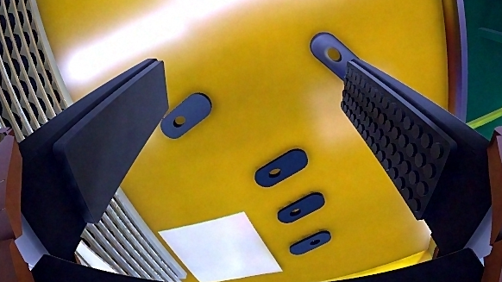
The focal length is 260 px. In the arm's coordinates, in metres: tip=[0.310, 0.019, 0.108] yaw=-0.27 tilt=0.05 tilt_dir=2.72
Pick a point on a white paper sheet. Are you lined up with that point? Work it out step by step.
White paper sheet: at (232, 247)
Where the gripper would land: (260, 40)
Error right in the image ≈ -0.033 m
Error up in the image ≈ -0.250 m
Image right, in the arm's axes = (cos(yaw), sin(yaw)) = (cos(-0.27), sin(-0.27)) = (0.964, -0.267)
Image up, in the arm's axes = (-sin(yaw), cos(yaw)) = (0.267, 0.964)
Move = error right * image right + error up * image up = -0.033 * (0.964, -0.267) + (-0.250) * (0.267, 0.964) = (-0.099, -0.232) m
New position = tip + move = (0.310, 0.019) + (-0.099, -0.232) = (0.211, -0.213) m
Length of the move = sqrt((-0.099)^2 + (-0.232)^2) = 0.252 m
Lined up (within 0.02 m)? 0.252 >= 0.02, so no
